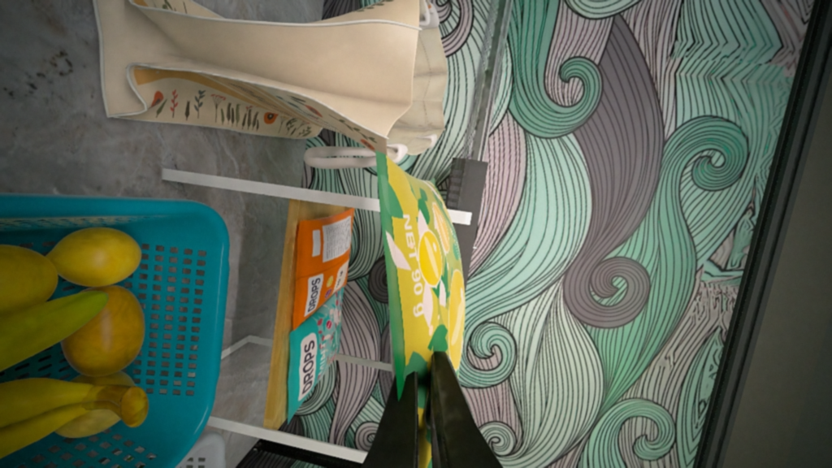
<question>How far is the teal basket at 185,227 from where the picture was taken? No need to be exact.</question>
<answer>30cm</answer>
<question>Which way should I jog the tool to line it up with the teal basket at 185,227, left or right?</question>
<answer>left</answer>
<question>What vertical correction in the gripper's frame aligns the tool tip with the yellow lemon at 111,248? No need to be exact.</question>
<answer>6cm down</answer>
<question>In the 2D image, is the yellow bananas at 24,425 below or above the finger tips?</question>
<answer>below</answer>
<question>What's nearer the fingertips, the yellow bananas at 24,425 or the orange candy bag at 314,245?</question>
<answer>the orange candy bag</answer>
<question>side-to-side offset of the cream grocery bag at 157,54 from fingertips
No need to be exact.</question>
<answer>26cm to the left</answer>
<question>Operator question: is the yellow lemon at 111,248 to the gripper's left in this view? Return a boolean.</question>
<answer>true</answer>
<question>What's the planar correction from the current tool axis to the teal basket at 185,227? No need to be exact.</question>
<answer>23cm to the left, 6cm down</answer>
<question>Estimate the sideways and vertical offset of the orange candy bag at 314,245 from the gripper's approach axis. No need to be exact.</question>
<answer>12cm to the left, 11cm down</answer>
